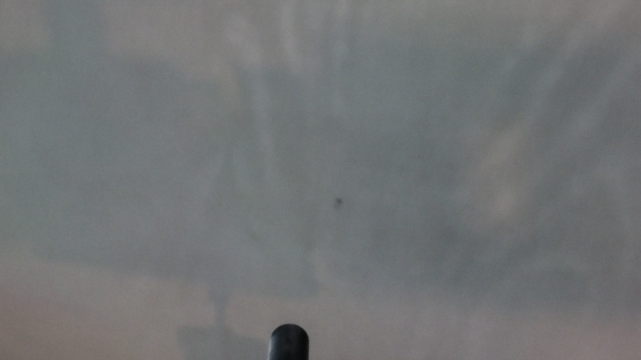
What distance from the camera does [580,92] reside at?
199mm

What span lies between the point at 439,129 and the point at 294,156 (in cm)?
6.3

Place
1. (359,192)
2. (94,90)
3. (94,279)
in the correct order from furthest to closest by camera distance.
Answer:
(94,279) → (94,90) → (359,192)

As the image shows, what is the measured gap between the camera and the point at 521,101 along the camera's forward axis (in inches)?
8.10

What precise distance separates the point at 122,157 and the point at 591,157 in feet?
0.671

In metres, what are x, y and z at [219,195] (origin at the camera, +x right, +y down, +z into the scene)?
(-0.047, 0.007, 0.258)

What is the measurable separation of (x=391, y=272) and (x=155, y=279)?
124mm

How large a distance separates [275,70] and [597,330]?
0.554 ft

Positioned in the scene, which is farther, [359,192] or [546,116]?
[359,192]

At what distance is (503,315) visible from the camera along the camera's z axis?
23.6 cm

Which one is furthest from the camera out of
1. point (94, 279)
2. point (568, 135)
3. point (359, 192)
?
point (94, 279)

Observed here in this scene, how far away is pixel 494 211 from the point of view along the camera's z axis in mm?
222

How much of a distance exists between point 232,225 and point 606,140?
161 mm

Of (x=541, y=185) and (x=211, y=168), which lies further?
(x=211, y=168)

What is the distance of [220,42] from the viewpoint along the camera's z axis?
233mm

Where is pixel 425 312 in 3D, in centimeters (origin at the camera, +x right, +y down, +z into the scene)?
(4.7, 5.9, 24.6)

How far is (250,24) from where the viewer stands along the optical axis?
0.227 m

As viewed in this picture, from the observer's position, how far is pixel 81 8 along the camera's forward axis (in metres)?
0.247

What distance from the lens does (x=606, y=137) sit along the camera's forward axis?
20.1 centimetres

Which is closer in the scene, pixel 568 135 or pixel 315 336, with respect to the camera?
pixel 568 135

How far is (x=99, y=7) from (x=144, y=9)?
0.074ft

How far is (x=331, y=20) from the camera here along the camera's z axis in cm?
21.7

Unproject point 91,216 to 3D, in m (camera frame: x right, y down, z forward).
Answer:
(-0.118, 0.019, 0.285)
